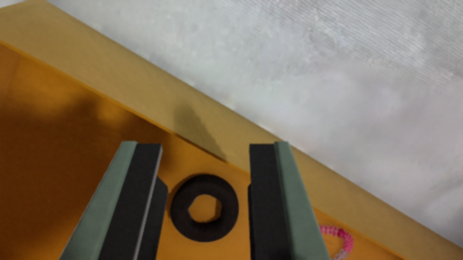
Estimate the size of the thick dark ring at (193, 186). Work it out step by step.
True span ≈ 4.3 cm
Edges: (170, 208), (238, 208)
Span in pixels = 238 - 170 = 68 px
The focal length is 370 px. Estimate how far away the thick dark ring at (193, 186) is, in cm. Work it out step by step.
Depth = focal length * true span / span in pixels = 370 * 4.3 / 68 = 23.4 cm
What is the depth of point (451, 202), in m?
0.253
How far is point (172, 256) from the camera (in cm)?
26.0
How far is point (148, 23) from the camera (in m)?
0.196
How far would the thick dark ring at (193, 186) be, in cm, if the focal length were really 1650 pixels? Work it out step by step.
Depth = focal length * true span / span in pixels = 1650 * 4.3 / 68 = 104.3 cm
